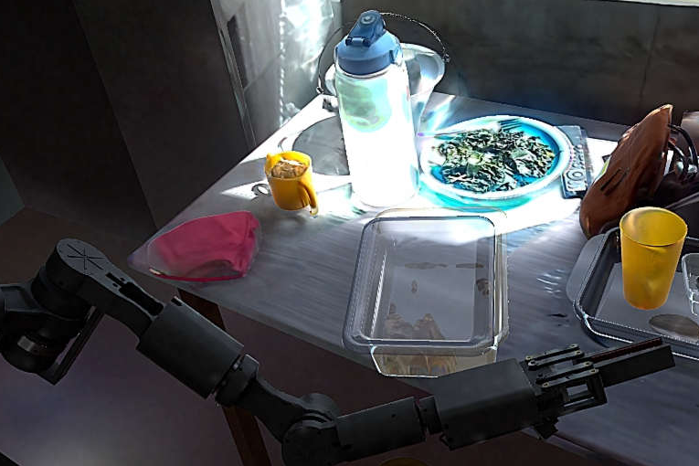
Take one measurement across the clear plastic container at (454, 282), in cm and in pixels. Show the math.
True span ≈ 17.8 cm
Opposite edges: (351, 286), (495, 286)
Apparent span = 495 − 351 = 144 px
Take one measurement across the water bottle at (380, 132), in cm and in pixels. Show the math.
True span ≈ 10.8 cm
Opposite edges: (344, 138), (413, 127)
Apparent span = √((413 − 344)² + (138 − 127)²) = 70 px
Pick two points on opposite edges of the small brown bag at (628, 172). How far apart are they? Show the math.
True span ≈ 17.0 cm
Opposite edges: (582, 201), (689, 136)
Apparent span = √((689 − 582)² + (201 − 136)²) = 125 px
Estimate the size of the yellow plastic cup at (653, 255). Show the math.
True span ≈ 13.0 cm
Opposite edges: (653, 207), (653, 309)
Apparent span = 309 − 207 = 102 px
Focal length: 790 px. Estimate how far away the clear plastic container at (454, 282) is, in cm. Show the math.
Depth = focal length × true span ÷ apparent span = 790 × 17.8 ÷ 144 = 97.7 cm
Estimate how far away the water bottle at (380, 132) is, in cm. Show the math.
Depth = focal length × true span ÷ apparent span = 790 × 10.8 ÷ 70 = 121.9 cm
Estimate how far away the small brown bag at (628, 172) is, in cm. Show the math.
Depth = focal length × true span ÷ apparent span = 790 × 17.0 ÷ 125 = 107.4 cm
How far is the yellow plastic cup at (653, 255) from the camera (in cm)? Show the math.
Depth = focal length × true span ÷ apparent span = 790 × 13.0 ÷ 102 = 100.7 cm
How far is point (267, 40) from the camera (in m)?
1.58
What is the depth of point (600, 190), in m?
1.12
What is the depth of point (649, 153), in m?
1.04
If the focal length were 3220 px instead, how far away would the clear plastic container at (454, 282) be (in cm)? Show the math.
Depth = focal length × true span ÷ apparent span = 3220 × 17.8 ÷ 144 = 398.0 cm
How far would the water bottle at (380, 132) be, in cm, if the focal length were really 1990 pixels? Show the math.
Depth = focal length × true span ÷ apparent span = 1990 × 10.8 ÷ 70 = 307.0 cm
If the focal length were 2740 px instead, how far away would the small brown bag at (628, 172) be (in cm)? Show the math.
Depth = focal length × true span ÷ apparent span = 2740 × 17.0 ÷ 125 = 372.6 cm
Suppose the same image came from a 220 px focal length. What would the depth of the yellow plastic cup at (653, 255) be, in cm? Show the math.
Depth = focal length × true span ÷ apparent span = 220 × 13.0 ÷ 102 = 28.0 cm
